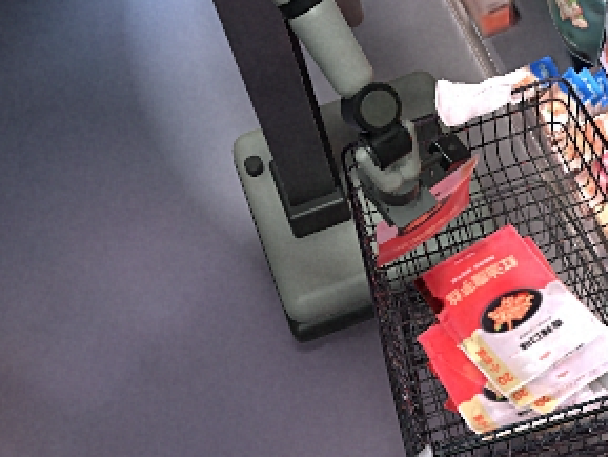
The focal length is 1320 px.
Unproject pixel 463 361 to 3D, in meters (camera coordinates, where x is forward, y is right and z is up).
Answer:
(1.959, 0.233, -0.194)

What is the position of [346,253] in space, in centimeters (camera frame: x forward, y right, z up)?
(272.4, 8.6, -5.2)

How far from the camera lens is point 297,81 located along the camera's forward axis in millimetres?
2339

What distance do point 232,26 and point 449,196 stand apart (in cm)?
47.7

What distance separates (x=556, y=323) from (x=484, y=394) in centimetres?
14.4

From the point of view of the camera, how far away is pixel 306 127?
2469mm

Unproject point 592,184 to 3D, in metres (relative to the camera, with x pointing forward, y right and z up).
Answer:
(2.659, 0.568, 0.088)

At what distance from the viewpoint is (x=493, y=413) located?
189.8 cm

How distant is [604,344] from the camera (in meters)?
1.874

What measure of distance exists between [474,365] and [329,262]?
0.810 metres

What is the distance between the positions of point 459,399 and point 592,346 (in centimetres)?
20.2

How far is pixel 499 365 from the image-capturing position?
6.264 feet

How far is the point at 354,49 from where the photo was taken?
1.618 metres

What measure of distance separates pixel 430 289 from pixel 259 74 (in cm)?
51.1

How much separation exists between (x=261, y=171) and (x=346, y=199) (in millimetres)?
239

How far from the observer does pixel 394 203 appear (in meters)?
1.759

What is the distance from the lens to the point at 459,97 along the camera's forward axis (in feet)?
6.529

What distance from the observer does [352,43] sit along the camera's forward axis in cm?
161.7
